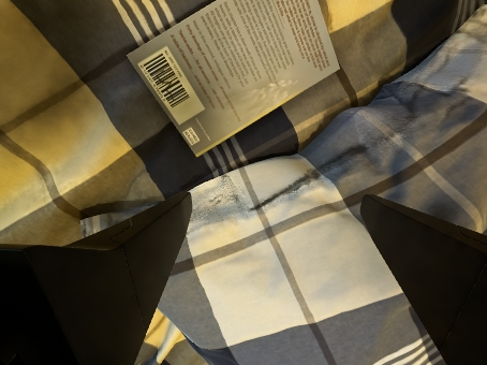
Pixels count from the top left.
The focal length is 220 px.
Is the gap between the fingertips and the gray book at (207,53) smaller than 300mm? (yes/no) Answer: yes
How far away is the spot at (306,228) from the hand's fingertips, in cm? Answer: 9.7cm
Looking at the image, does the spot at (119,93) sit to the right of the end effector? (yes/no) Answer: no
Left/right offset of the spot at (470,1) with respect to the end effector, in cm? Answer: 21.5cm right
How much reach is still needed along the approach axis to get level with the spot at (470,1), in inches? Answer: 7.7in
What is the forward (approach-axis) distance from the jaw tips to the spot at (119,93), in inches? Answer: 4.2in
